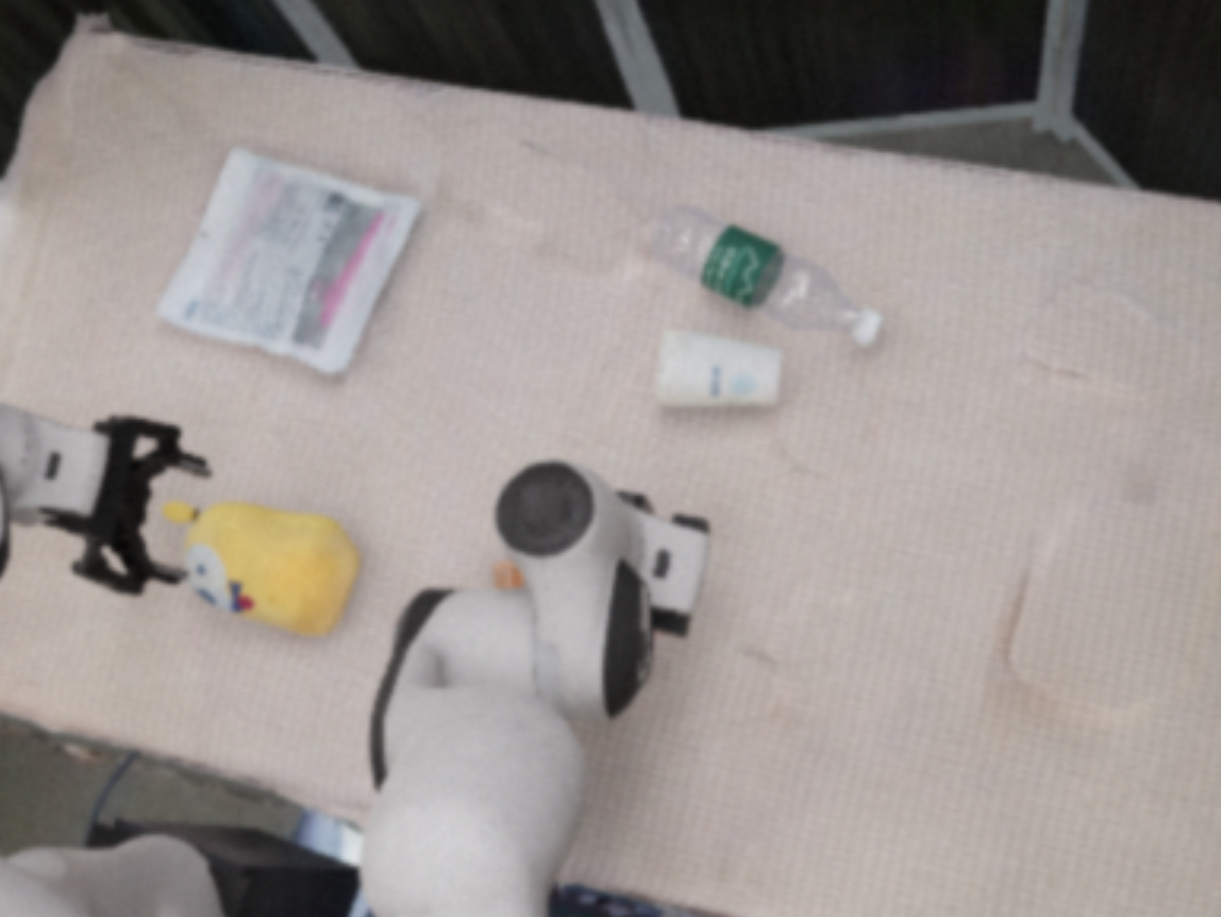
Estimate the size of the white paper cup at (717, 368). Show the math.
Real size ≈ 8.6 cm
Edge pixels: (682, 368), (779, 368)
Size in the image = 779 - 682 = 97 px
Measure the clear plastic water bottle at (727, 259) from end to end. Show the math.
Real size ≈ 20.1 cm
Edge pixels: (657, 225), (856, 321)
Size in the image = sqrt((856 - 657)^2 + (321 - 225)^2) = 221 px
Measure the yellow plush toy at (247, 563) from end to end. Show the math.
Real size ≈ 15.9 cm
Edge pixels: (184, 553), (354, 581)
Size in the image = sqrt((354 - 184)^2 + (581 - 553)^2) = 172 px
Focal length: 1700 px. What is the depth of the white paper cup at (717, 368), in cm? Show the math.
Depth = focal length * real size / size in the image = 1700 * 8.6 / 97 = 150.7 cm
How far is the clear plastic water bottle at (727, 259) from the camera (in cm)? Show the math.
Depth = focal length * real size / size in the image = 1700 * 20.1 / 221 = 154.6 cm
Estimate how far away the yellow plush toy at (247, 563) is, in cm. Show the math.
Depth = focal length * real size / size in the image = 1700 * 15.9 / 172 = 157.2 cm
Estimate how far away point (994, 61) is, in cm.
212.5
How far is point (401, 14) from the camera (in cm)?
222.9
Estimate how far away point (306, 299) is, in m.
1.65
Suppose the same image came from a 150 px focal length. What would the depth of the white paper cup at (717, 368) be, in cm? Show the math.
Depth = focal length * real size / size in the image = 150 * 8.6 / 97 = 13.3 cm
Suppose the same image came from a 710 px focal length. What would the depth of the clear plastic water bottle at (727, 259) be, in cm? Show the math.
Depth = focal length * real size / size in the image = 710 * 20.1 / 221 = 64.6 cm
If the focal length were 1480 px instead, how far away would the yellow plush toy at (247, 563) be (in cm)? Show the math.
Depth = focal length * real size / size in the image = 1480 * 15.9 / 172 = 136.8 cm
